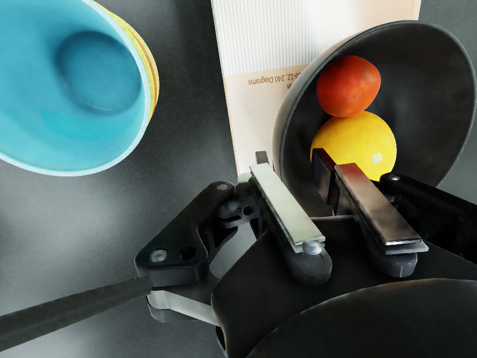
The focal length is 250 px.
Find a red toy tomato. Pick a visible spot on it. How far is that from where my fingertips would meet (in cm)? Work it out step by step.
Where the fingertips would meet: pixel (287, 163), depth ≈ 17.2 cm
Red toy tomato: pixel (361, 87), depth ≈ 18.7 cm
Forward = object depth - fingertip depth = 18.7 - 17.2 = 1.5 cm
Right of the fingertips ≈ 5.6 cm
Down from the fingertips ≈ -5.7 cm
Total distance = √(forward² + right² + down²) = √(1.5² + 5.6² + (-5.7)²) = 8.1 cm
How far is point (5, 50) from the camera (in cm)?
12.3
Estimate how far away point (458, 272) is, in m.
0.075
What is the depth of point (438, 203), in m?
0.102
